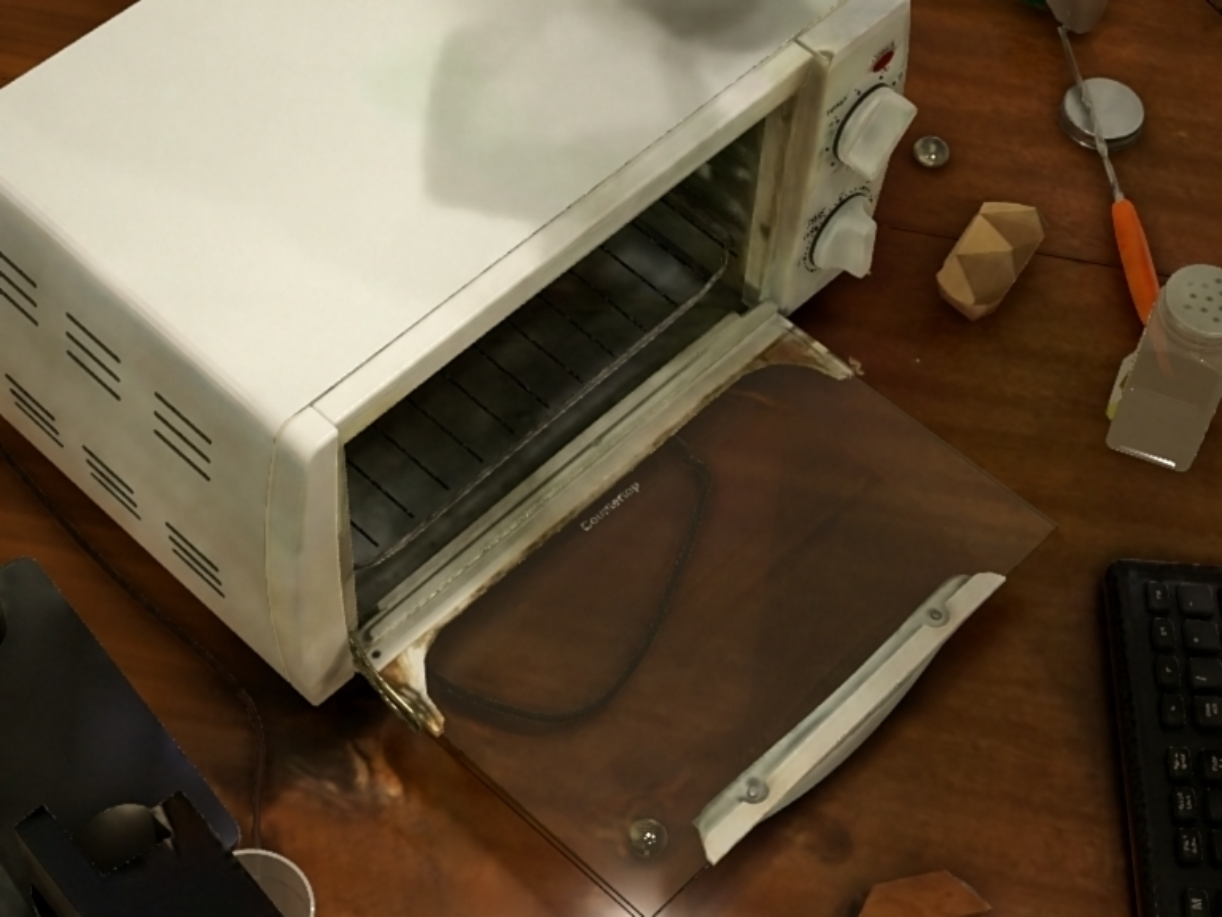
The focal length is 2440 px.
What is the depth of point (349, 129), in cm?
98.8
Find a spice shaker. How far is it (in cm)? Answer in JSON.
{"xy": [1179, 408], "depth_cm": 112.4}
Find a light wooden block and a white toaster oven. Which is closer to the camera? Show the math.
Light wooden block: at (1006, 226), depth: about 120.8 cm
White toaster oven: at (395, 308), depth: about 93.8 cm
Comparison: 93.8 < 120.8
Answer: white toaster oven
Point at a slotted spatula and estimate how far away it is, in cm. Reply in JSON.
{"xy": [1081, 13], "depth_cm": 131.0}
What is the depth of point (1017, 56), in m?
1.308
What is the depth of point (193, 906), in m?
0.683
